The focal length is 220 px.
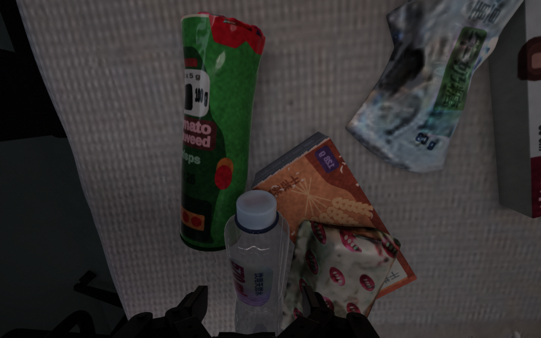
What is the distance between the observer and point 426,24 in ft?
0.623

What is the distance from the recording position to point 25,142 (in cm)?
99.5

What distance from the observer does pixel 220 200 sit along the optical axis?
0.661ft

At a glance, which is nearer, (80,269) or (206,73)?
(206,73)

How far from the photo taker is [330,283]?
0.688 ft

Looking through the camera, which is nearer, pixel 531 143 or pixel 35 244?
pixel 531 143

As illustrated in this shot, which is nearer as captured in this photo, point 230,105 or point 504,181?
point 230,105

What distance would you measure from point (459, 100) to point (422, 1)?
9.5cm

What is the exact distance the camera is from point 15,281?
1215 mm

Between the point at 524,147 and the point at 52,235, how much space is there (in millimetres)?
1713

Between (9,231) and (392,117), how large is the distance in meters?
1.787

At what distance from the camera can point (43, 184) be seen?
105.1 centimetres

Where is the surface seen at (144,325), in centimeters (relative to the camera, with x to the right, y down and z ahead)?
(-7.2, 8.9, 12.2)

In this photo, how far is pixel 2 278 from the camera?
3.968ft

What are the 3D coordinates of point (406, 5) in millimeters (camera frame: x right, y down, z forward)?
(127, -154, 201)

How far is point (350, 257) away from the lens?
0.197 metres

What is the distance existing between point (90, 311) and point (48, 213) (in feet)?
2.118
